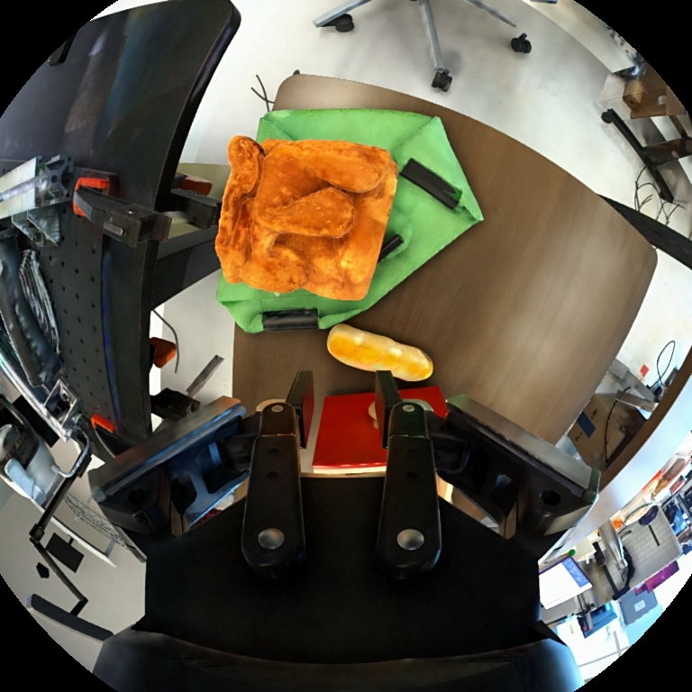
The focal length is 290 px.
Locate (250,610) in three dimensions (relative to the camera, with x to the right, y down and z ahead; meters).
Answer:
(-0.016, 0.045, 0.031)

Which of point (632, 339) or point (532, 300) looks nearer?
point (532, 300)

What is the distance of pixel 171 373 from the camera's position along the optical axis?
3.983 feet

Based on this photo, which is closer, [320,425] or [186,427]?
[186,427]

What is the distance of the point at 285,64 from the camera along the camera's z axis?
1.959 ft

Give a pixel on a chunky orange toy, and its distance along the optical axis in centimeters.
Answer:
[312,246], 17.9 centimeters

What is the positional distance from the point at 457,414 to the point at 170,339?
132.4cm

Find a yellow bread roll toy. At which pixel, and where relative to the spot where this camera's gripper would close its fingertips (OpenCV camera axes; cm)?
[353,351], offset (0.7, -1.6, 9.9)

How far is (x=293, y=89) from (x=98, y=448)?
528 millimetres

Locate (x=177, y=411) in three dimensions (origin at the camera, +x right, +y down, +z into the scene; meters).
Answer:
(-0.220, 0.085, 0.321)

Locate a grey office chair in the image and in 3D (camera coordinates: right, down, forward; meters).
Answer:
[441, 82], at (0.287, -0.797, 0.567)

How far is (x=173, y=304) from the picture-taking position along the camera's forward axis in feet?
3.408

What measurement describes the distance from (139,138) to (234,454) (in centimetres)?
21.7

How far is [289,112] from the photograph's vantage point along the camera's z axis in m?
0.164

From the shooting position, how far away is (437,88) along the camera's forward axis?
0.614 metres

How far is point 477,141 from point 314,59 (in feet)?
2.943

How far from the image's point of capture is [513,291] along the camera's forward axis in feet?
0.748

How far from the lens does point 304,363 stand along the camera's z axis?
277 mm

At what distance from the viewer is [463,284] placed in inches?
9.03

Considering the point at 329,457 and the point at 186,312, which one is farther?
the point at 186,312
